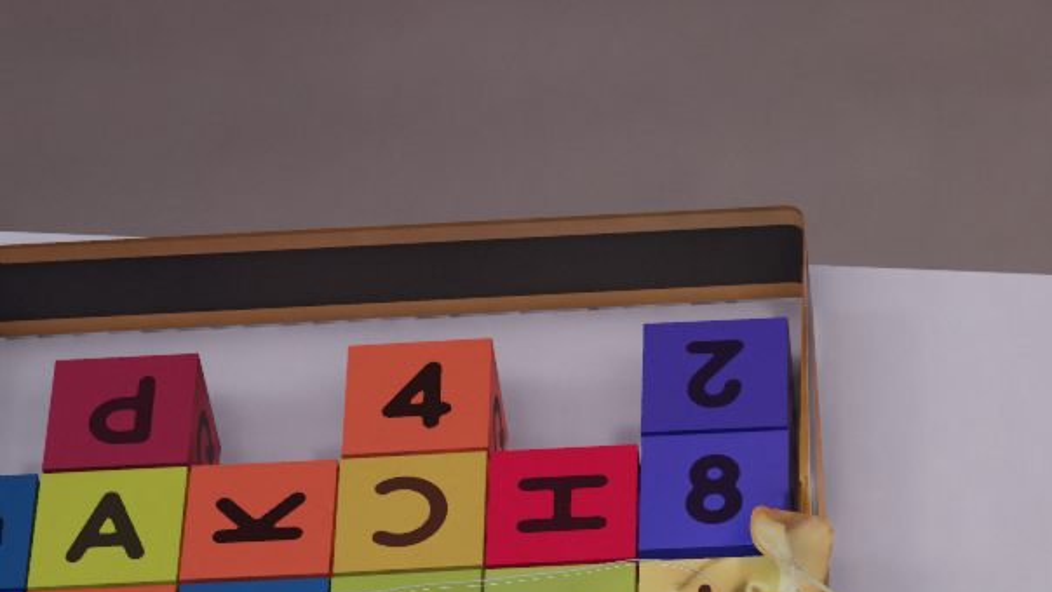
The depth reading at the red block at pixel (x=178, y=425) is one hundred sixty-three centimetres.
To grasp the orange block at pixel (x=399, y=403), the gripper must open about six centimetres.
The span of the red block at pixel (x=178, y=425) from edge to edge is six centimetres.
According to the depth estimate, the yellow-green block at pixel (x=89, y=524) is one hundred sixty centimetres from the camera.
